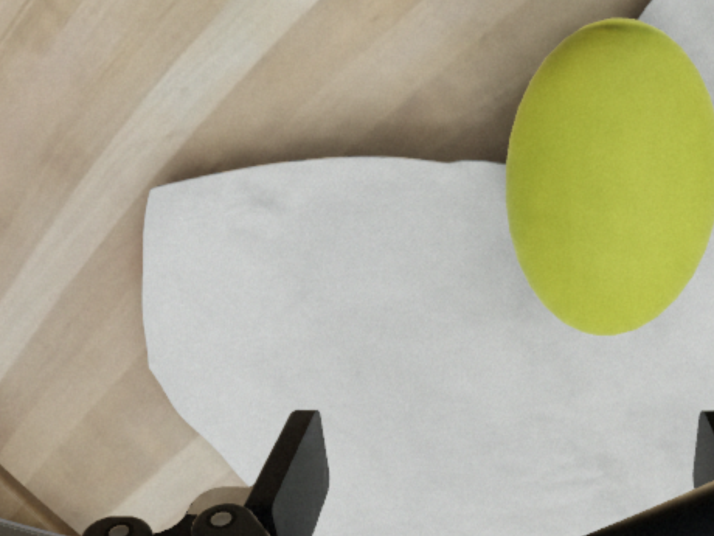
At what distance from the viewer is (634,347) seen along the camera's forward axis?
0.953 ft

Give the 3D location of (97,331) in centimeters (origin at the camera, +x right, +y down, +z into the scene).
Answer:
(-13.8, 3.1, 36.6)

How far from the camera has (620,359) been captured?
29.3 cm

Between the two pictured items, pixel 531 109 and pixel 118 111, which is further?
pixel 118 111

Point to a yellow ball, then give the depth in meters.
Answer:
(626, 230), 0.197 meters

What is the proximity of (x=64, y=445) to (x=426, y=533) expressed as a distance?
0.224 metres

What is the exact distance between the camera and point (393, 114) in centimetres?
28.4

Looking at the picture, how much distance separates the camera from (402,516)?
0.367 metres

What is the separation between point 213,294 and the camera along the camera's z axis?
32.6 cm

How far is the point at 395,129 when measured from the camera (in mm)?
286

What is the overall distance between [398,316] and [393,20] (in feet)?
0.400

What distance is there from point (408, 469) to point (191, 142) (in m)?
0.186

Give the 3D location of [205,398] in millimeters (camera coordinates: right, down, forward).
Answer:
(-76, 62, 350)

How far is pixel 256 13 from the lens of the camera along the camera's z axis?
279mm

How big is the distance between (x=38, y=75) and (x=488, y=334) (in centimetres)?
23.7

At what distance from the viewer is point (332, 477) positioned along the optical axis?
36.5 centimetres
